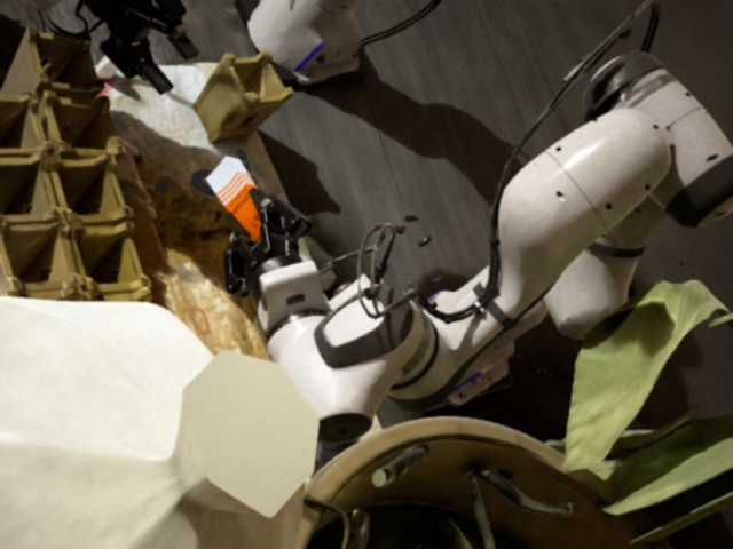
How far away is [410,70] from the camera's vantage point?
87.64 inches

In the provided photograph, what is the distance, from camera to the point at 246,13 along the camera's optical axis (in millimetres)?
2012

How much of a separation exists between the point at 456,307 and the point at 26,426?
78.0 centimetres

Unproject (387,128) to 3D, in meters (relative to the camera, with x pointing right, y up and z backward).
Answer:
(0.038, 0.261, -2.107)

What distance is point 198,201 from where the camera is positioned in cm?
175.1

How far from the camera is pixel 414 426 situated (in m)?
1.15

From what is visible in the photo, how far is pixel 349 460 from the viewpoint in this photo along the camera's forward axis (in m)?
1.09

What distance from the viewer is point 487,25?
2.45 m

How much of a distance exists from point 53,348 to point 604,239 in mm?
962

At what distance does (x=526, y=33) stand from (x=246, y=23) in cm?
75.0

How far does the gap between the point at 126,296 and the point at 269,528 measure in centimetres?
81.9

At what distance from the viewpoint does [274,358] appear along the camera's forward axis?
1316 millimetres

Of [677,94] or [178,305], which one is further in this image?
[178,305]

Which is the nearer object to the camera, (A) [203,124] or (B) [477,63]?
(A) [203,124]

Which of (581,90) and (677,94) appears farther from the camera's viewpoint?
(581,90)

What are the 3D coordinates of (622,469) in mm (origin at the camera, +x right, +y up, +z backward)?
(293, -224, -1352)

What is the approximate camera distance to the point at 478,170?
220.1cm
